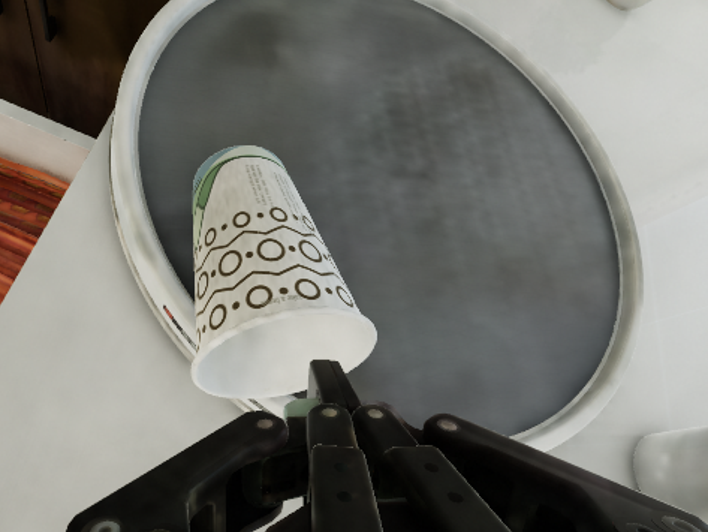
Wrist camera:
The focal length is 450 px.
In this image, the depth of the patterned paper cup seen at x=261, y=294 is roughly 18.3 cm.
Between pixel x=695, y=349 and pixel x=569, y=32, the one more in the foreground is pixel x=695, y=349.
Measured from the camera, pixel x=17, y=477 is 19.7 cm away.
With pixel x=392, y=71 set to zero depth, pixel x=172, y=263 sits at -17.2 cm.
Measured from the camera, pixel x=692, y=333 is 51.2 cm away.
